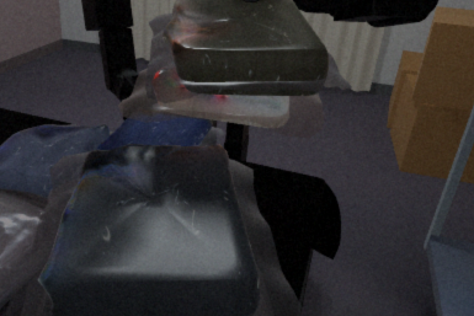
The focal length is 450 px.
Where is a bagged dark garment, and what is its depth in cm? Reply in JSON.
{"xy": [150, 272], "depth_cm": 29.8}
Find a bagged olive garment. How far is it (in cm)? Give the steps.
Pixel: (259, 31)
Edges: (150, 51), (322, 42)
Size in the image = sqrt((322 - 150)^2 + (51 - 42)^2) = 172 px
Actual size: about 19.4 cm
Distance = focal length * actual size / size in the image = 450 * 19.4 / 172 = 50.8 cm
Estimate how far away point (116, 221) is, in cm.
34.7
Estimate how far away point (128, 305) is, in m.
0.288
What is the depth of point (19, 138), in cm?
79.5
